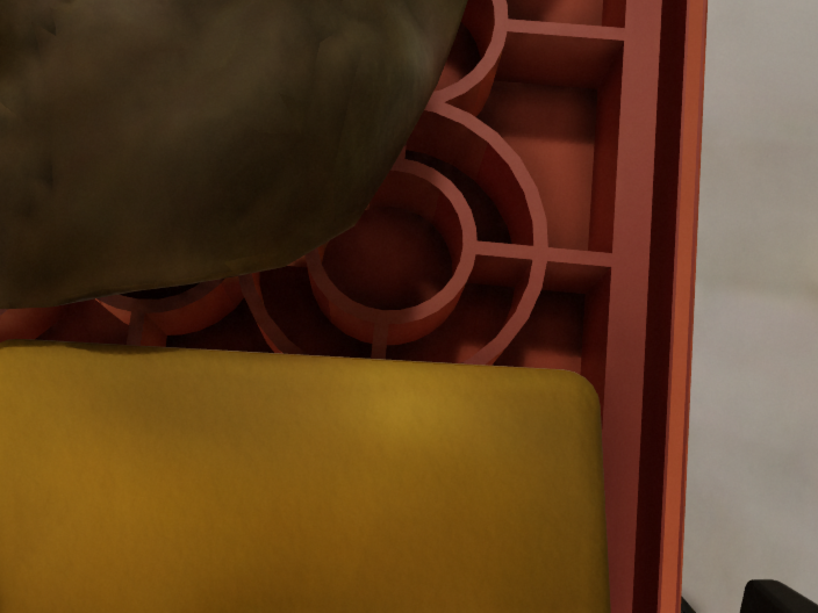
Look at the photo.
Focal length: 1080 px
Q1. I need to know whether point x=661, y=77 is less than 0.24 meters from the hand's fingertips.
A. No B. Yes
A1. B

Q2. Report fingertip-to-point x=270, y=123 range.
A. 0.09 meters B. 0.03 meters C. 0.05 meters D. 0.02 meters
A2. C

